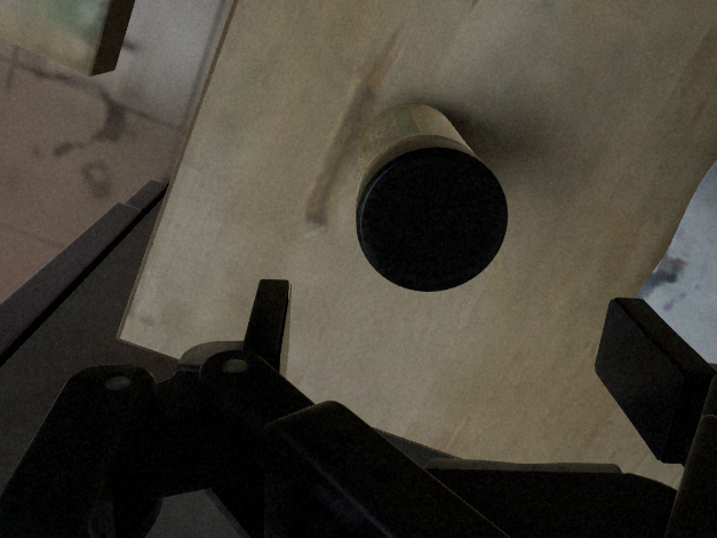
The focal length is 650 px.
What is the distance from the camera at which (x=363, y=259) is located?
1.066 feet

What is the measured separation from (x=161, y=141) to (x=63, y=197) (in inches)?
8.75

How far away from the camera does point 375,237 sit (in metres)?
0.210

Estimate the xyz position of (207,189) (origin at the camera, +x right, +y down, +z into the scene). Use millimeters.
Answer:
(-72, -38, 310)

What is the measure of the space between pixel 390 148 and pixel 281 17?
101 millimetres

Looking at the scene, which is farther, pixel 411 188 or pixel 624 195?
pixel 624 195

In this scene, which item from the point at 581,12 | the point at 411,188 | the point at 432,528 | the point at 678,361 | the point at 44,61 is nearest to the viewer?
the point at 432,528

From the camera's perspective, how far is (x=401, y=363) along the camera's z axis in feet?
1.139

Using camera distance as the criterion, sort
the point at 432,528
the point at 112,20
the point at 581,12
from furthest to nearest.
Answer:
1. the point at 112,20
2. the point at 581,12
3. the point at 432,528

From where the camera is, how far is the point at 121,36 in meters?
0.364

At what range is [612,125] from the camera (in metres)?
0.303

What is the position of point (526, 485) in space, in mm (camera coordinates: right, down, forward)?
(24, 31, 93)

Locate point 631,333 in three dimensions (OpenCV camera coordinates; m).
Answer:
(0.062, 0.015, 0.148)

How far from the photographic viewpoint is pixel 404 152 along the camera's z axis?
202mm

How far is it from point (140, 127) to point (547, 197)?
3.352ft

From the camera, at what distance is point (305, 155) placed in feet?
1.001

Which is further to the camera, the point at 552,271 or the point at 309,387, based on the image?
the point at 309,387

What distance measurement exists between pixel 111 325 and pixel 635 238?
57.0cm

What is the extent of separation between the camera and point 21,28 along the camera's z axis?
331 mm

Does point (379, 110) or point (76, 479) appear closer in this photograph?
point (76, 479)

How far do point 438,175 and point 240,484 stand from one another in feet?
0.387

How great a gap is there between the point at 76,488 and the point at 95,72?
311 millimetres

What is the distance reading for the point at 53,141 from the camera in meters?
1.192
